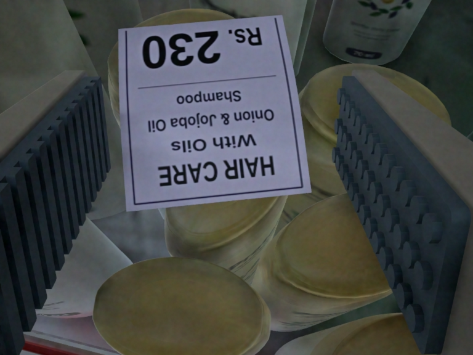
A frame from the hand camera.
what correction lines the end effector up with the white price label at (235, 90)? horizontal and vertical
Measure in mm. Answer in JSON. Count right and up as positive.
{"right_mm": 3, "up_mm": 1}
Which way must you shift to be aligned with the little gold lidded bottle at (168, 16): left or right? Answer in JSON.
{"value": "left"}
In this wrist-cam shot, is the point at (68, 258) on the left or the right side of the fingers? Answer in JSON.
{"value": "left"}
For the fingers to point straight at the point at (103, 261), how much horizontal and vertical travel is needed? Measure in mm. Answer in JSON. Use signs: + is right and up.
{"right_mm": -41, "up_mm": -66}
How should the TCP move, along its own three axes, to reach the point at (277, 121)? Measure in mm. Answer in JSON. Count right and up and forward as positive.
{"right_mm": 13, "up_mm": -5, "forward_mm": 13}
Tell me the up/down offset of the little gold lidded bottle at (168, 16) relative to the end effector's line of sight in the wrist image. Measure in mm. Answer in JSON. Positive means up.
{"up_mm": 15}
